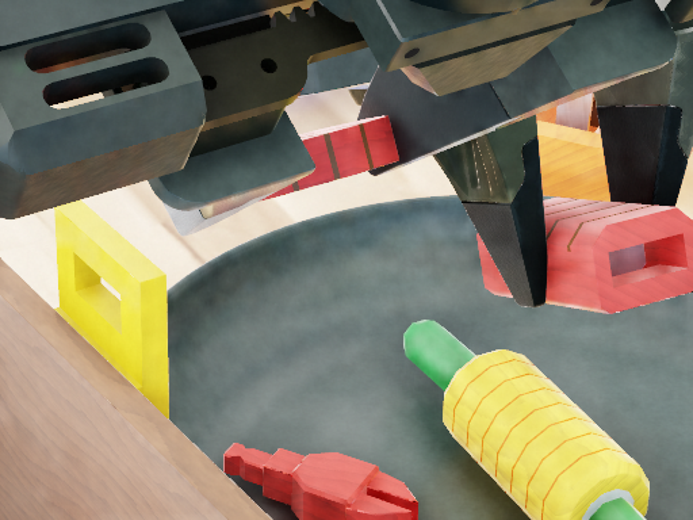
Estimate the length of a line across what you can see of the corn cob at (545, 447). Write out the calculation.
True span ~ 3.1 cm
Endpoints: (504, 490), (582, 411)
Apparent span = sqrt((582 - 504)**2 + (490 - 411)**2) = 111 px
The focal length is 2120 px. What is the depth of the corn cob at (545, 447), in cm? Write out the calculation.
Depth = focal length * true span / apparent span = 2120 * 3.1 / 111 = 59.2 cm
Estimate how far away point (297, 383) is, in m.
0.660
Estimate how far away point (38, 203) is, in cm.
34.9
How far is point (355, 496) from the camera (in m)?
0.591
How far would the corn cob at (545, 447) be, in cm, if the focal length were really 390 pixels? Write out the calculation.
Depth = focal length * true span / apparent span = 390 * 3.1 / 111 = 10.9 cm
